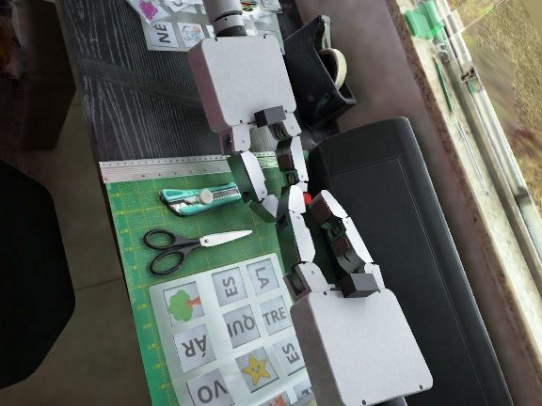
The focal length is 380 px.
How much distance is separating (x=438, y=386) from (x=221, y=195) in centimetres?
44.6

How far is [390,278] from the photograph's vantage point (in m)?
0.627

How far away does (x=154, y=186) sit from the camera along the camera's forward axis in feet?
1.796

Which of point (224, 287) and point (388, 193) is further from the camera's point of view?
point (388, 193)

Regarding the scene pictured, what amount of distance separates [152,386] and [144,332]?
65mm

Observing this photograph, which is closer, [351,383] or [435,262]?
[351,383]

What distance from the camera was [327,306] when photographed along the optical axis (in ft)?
1.469

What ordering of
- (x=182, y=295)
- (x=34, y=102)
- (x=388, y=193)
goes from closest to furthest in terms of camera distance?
(x=182, y=295) < (x=388, y=193) < (x=34, y=102)

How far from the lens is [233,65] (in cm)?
55.7

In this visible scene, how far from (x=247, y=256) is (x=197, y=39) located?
0.396 metres

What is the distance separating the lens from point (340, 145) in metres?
0.660

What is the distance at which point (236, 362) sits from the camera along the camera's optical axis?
0.528 meters

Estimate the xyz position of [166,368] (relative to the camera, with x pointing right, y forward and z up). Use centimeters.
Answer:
(-13.3, 48.1, -21.0)

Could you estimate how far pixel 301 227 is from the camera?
50.7cm

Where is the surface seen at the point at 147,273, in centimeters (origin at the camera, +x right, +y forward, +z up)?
(-16.4, 50.3, -9.4)

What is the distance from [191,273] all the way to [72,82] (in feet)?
2.145

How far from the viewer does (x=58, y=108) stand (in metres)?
0.989
